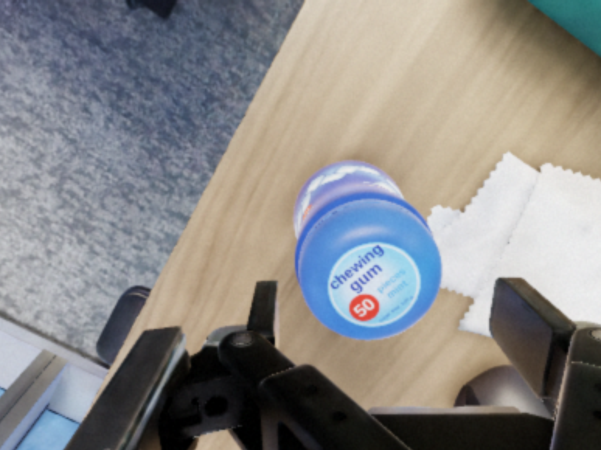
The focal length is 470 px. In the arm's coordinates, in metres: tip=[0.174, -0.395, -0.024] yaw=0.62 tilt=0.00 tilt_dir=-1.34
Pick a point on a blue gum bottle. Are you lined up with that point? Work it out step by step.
Blue gum bottle: pixel (309, 204)
Spot straight below the gripper: (379, 288)
Offset right in the image ≈ -0.024 m
Offset up in the image ≈ 0.017 m
Image right, in the arm's axes = (cos(yaw), sin(yaw)) = (cos(0.62), sin(0.62)) = (0.814, 0.581)
Image up, in the arm's axes = (-sin(yaw), cos(yaw)) = (-0.581, 0.814)
Move = offset right × image right + offset up × image up = -0.024 × (0.814, 0.581) + 0.017 × (-0.581, 0.814) = (-0.029, 0.000) m
Goal = tip + move = (0.174, -0.395) + (-0.029, 0.000) = (0.145, -0.395) m
Length of the move = √((-0.029)² + 0.000²) = 0.029 m
Lined up (within 0.02 m)? 0.029 ≥ 0.02, so no
